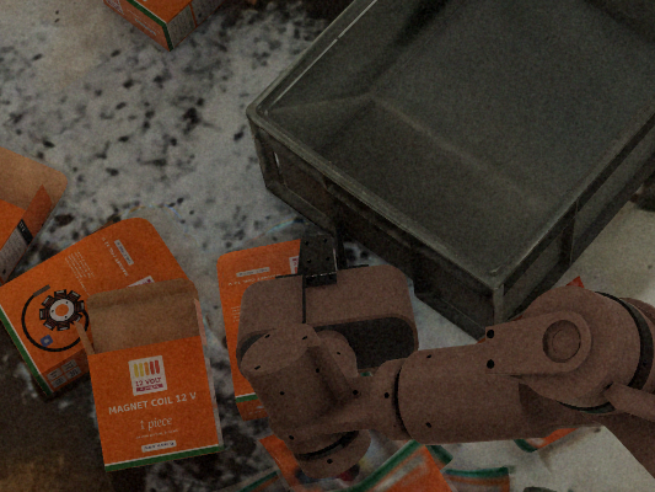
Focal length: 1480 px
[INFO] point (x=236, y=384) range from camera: 1.35 m.
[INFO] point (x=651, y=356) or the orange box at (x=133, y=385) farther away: The orange box at (x=133, y=385).
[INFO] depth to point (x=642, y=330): 0.83 m.
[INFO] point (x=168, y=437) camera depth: 1.33 m.
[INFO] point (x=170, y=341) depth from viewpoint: 1.34 m.
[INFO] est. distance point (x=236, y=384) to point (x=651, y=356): 0.58 m.
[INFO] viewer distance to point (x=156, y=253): 1.44 m.
